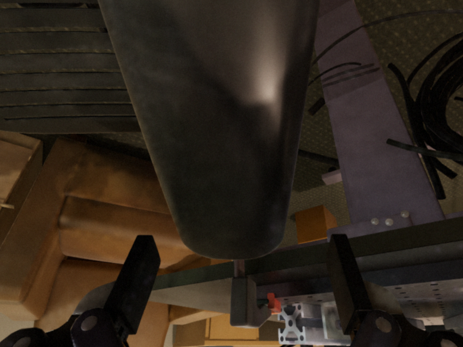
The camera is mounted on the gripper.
How far across, left or right, is the spot at (460, 147) from the jaws?
Right 181 millimeters.
tcp to the spot at (460, 147) along the approach axis, how far
99 millimeters.
How far off is the spot at (329, 55) from the hand's fingertips?
381 millimeters.
